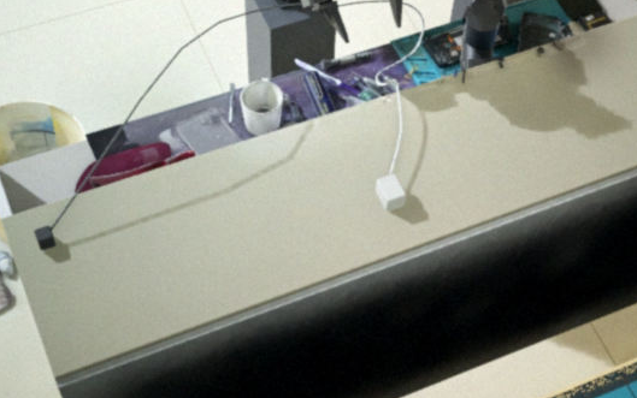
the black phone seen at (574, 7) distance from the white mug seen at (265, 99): 0.65 m
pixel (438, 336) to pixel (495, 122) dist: 0.40 m
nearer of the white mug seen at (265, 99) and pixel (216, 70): The white mug seen at (265, 99)
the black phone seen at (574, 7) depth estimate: 2.24 m
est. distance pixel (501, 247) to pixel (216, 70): 1.48 m
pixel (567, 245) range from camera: 1.91 m
